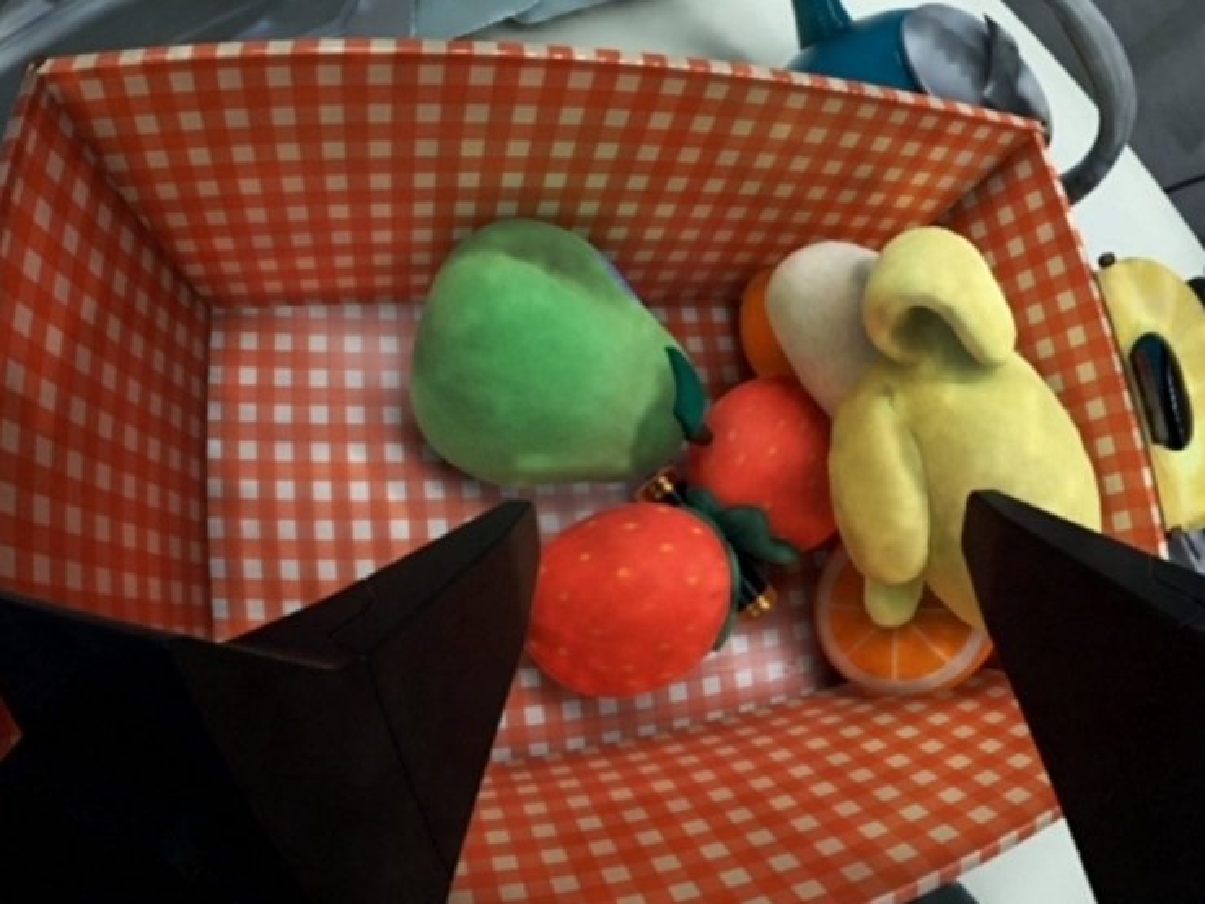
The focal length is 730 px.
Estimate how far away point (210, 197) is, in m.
0.142
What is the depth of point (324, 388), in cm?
18.5
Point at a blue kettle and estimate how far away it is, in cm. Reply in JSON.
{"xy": [1104, 48], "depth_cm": 19.3}
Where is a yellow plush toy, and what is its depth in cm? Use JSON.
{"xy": [912, 328], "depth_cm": 16.2}
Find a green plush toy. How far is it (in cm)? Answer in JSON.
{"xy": [508, 342], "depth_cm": 15.7}
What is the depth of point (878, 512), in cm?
15.7
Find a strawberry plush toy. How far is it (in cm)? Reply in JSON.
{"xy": [626, 562], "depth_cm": 15.9}
